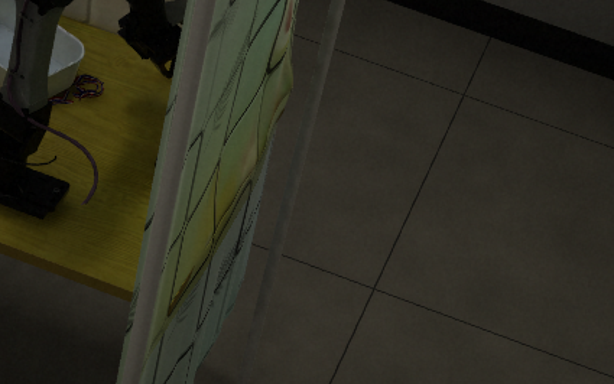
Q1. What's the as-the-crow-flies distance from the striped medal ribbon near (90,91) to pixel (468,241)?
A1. Roughly 4.4 feet.

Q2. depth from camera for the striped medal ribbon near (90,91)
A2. 10.9 feet.

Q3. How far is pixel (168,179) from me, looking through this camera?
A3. Roughly 8.1 feet from the viewpoint.

